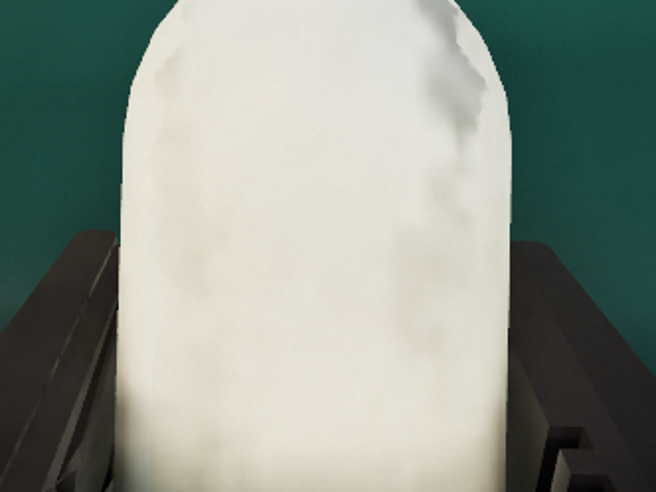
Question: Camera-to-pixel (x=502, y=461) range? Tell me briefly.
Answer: Estimated at 53 mm.

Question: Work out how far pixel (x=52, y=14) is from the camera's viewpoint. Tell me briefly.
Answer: 103 mm from the camera.

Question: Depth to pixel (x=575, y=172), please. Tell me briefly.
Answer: 107 mm or so.

